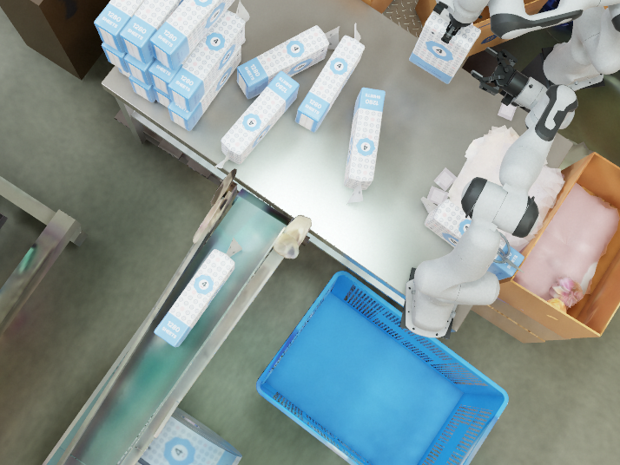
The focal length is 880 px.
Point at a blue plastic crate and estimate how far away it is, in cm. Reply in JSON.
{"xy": [339, 340], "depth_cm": 365.1}
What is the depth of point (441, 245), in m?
2.999
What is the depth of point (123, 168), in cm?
375.2
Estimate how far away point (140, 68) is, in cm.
272.8
